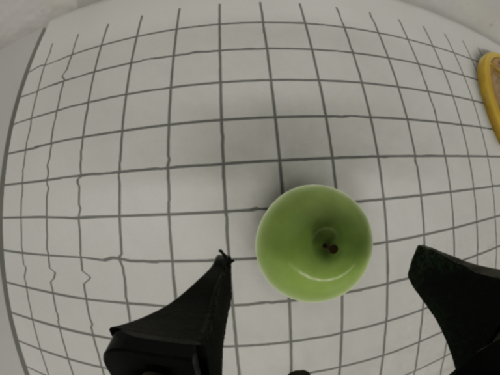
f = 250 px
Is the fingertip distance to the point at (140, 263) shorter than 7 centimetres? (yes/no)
No
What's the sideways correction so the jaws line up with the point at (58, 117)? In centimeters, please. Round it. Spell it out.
Left twenty-five centimetres
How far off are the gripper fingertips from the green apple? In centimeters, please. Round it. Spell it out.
Two centimetres
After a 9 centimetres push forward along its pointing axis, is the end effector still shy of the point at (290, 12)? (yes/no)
Yes
